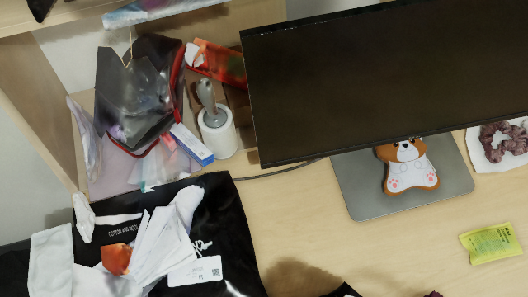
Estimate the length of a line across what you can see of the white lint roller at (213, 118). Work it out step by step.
Real size ≈ 6.5 cm
Opposite edges: (198, 123), (232, 114)
Size in the image = √((232 − 198)² + (123 − 114)²) = 35 px
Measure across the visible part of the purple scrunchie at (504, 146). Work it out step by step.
Real size ≈ 8.7 cm
Opposite edges: (482, 146), (525, 131)
Size in the image = √((525 − 482)² + (146 − 131)²) = 46 px
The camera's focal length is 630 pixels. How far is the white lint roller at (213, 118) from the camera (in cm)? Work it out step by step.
Depth = focal length × real size / size in the image = 630 × 6.5 / 35 = 117.0 cm
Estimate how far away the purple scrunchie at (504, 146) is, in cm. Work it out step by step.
Depth = focal length × real size / size in the image = 630 × 8.7 / 46 = 119.2 cm
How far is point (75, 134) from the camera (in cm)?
130.6
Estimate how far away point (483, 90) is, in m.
0.987
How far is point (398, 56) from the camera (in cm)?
86.5
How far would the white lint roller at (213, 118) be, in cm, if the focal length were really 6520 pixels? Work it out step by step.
Depth = focal length × real size / size in the image = 6520 × 6.5 / 35 = 1210.9 cm
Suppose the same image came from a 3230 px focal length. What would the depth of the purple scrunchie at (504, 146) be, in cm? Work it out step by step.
Depth = focal length × real size / size in the image = 3230 × 8.7 / 46 = 610.9 cm
